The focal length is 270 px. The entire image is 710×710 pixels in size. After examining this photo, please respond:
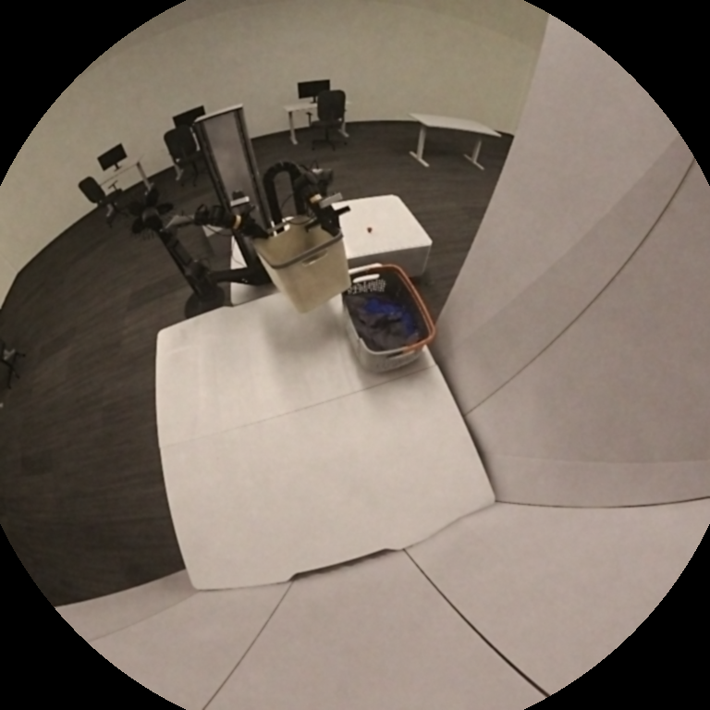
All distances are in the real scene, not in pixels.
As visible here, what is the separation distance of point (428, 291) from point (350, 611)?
85.60 inches

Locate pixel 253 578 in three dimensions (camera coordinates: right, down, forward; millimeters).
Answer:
(-352, 777, 671)

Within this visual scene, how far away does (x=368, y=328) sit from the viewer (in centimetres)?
102.1

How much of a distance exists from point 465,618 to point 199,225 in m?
1.26

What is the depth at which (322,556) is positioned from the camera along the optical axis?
725 millimetres

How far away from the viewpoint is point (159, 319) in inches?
80.87

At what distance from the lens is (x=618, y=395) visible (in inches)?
13.07

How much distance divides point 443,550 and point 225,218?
123.9 centimetres

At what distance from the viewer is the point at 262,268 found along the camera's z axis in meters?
1.23

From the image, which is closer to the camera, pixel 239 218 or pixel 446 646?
pixel 446 646

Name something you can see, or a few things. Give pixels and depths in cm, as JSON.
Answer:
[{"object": "fan", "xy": [152, 217], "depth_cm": 117.8}, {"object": "beige box", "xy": [325, 270], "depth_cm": 81.2}, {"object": "grey plastic basket", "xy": [395, 279], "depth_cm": 107.4}]

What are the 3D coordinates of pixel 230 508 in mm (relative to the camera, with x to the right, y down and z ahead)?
(-442, 548, 786)

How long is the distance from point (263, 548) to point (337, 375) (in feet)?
2.31

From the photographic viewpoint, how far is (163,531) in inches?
49.96

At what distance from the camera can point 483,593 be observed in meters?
0.31

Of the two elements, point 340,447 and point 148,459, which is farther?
point 148,459

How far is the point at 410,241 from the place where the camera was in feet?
5.87

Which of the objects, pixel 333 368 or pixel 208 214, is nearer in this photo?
pixel 208 214
